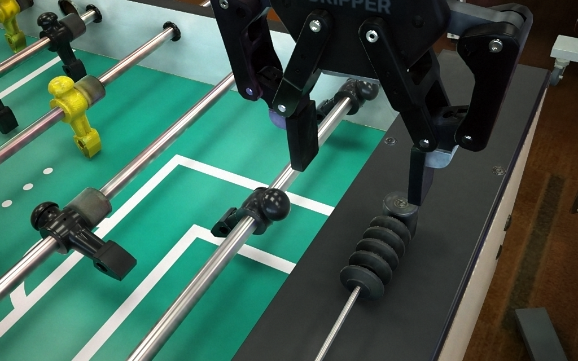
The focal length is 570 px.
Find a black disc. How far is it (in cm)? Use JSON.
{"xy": [363, 277], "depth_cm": 37.1}
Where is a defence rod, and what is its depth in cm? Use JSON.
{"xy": [49, 220], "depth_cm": 51.2}
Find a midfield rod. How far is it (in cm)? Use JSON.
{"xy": [68, 32], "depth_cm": 80.9}
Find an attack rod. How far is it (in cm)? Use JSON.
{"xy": [82, 97], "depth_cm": 67.3}
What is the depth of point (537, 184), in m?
1.681
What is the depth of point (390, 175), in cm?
48.9
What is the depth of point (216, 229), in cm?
56.1
